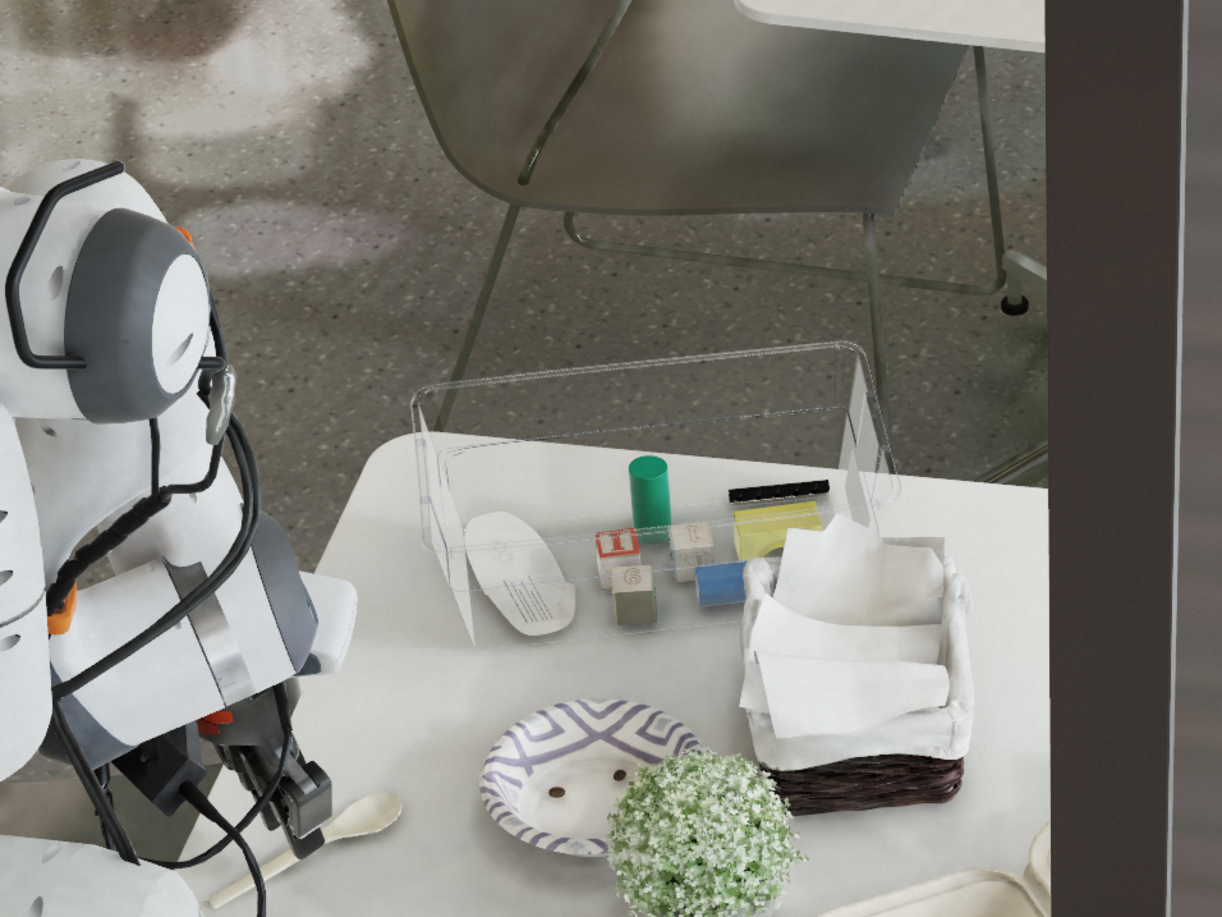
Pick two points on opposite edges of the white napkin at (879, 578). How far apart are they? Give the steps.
Real span ≈ 11.4 cm
Endpoints: (782, 557), (943, 593)
Apparent span = √((943 − 782)² + (593 − 557)²) = 165 px
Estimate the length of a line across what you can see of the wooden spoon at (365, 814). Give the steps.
Real span ≈ 4.9 cm
Endpoints: (330, 824), (401, 806)
Apparent span = √((401 − 330)² + (824 − 806)²) = 73 px
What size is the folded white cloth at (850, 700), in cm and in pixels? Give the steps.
Real span ≈ 11.0 cm
Endpoints: (765, 694), (934, 706)
Apparent span = √((934 − 765)² + (706 − 694)²) = 169 px
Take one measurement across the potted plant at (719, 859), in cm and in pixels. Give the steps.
Real span ≈ 11.9 cm
Endpoints: (629, 789), (775, 903)
Apparent span = √((775 − 629)² + (903 − 789)²) = 185 px
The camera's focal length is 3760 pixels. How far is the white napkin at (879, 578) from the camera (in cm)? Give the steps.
Depth = focal length × real span ÷ apparent span = 3760 × 11.4 ÷ 165 = 259.8 cm
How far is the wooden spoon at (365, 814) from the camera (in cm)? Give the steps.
Depth = focal length × real span ÷ apparent span = 3760 × 4.9 ÷ 73 = 252.4 cm
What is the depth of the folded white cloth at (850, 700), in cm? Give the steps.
Depth = focal length × real span ÷ apparent span = 3760 × 11.0 ÷ 169 = 244.7 cm
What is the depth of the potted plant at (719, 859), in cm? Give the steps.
Depth = focal length × real span ÷ apparent span = 3760 × 11.9 ÷ 185 = 241.9 cm
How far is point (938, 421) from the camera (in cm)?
407.0
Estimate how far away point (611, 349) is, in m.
4.193
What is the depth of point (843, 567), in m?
2.571
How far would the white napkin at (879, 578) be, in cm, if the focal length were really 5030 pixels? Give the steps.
Depth = focal length × real span ÷ apparent span = 5030 × 11.4 ÷ 165 = 347.5 cm
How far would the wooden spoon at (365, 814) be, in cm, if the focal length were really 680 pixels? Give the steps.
Depth = focal length × real span ÷ apparent span = 680 × 4.9 ÷ 73 = 45.6 cm
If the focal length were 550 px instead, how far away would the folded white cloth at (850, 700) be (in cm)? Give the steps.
Depth = focal length × real span ÷ apparent span = 550 × 11.0 ÷ 169 = 35.8 cm
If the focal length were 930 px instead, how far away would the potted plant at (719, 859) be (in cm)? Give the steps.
Depth = focal length × real span ÷ apparent span = 930 × 11.9 ÷ 185 = 59.8 cm
